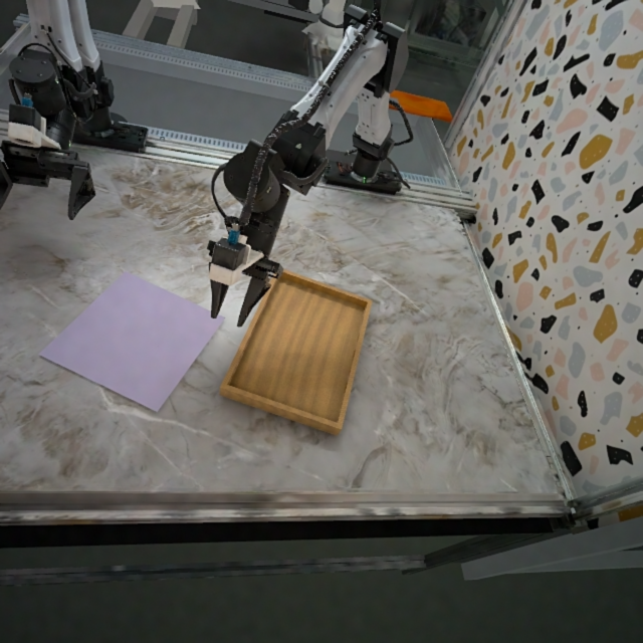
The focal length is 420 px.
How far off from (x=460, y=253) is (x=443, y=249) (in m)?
0.043

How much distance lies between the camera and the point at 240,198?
49.9 centimetres

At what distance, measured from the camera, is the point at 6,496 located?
50.9 cm

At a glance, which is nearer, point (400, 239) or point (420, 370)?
point (420, 370)

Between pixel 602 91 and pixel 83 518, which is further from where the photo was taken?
pixel 602 91

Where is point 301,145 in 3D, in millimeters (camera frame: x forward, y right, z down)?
(564, -26, -237)

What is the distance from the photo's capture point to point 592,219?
2.474 feet

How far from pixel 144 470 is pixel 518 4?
4.094ft

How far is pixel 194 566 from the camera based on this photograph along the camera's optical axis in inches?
39.74

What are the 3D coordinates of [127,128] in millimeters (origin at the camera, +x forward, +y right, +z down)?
(912, -423, -421)

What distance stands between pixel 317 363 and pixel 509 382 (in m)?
0.369

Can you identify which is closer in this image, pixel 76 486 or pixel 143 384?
pixel 76 486

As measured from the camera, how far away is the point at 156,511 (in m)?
0.536

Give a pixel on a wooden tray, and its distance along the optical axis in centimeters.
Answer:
[265, 298], 73.4 centimeters

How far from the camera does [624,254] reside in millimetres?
685

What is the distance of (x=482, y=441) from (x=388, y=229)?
508mm

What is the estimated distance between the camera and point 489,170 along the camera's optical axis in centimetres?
107.3

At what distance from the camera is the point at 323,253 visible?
87.2 centimetres
